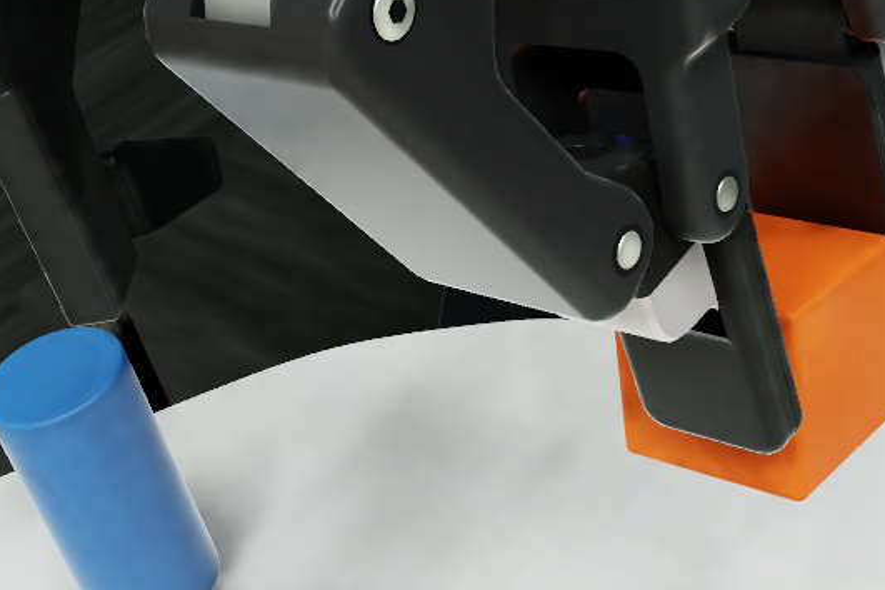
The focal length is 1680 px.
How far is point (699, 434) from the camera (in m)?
0.226
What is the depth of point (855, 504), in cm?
31.2
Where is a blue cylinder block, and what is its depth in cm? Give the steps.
Pixel: (112, 464)
Endpoints: (33, 505), (168, 444)
Apparent span = sqrt((168 - 33)**2 + (505 - 444)**2) = 148 px
Real span ~ 2.9 cm
Depth = focal length * real span / apparent span = 1680 * 2.9 / 148 = 32.9 cm
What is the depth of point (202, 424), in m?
0.391
